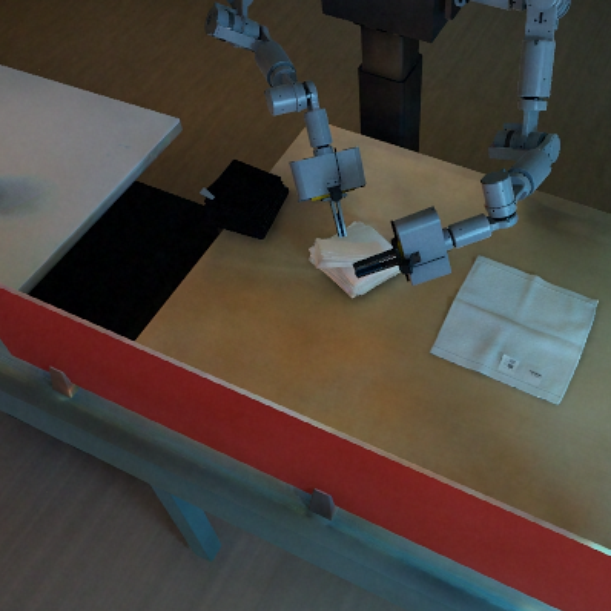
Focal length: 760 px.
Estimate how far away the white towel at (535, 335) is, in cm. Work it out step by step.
True size ~ 30.7 cm
Opposite edges: (452, 302), (581, 354)
Size in the image = sqrt((581 - 452)**2 + (354 - 302)**2) = 139 px
Distance = focal length * true size / size in the image = 760 * 30.7 / 139 = 167.9 cm
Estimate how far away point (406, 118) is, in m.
2.134
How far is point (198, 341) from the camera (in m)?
1.701
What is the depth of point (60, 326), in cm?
132.3
